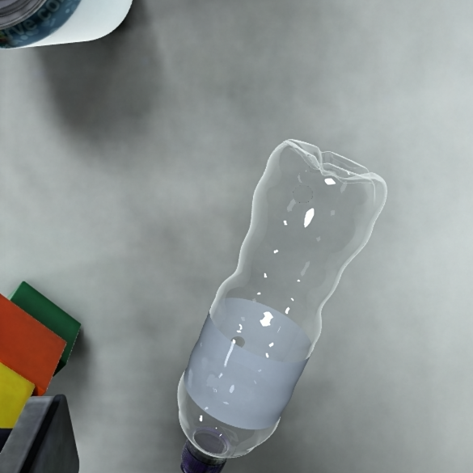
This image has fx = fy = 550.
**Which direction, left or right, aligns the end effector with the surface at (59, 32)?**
left

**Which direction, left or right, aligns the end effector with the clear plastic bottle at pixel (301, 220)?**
right

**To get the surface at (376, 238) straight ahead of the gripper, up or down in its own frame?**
down

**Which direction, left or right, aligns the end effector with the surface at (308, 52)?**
right

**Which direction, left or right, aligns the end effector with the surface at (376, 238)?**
right

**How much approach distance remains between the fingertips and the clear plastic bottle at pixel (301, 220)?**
17.4 cm

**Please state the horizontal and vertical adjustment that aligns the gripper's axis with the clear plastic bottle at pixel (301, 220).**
right by 1.9 cm, down by 4.1 cm

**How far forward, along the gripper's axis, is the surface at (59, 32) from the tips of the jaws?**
10.4 cm

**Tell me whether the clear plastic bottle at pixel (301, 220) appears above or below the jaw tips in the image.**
above

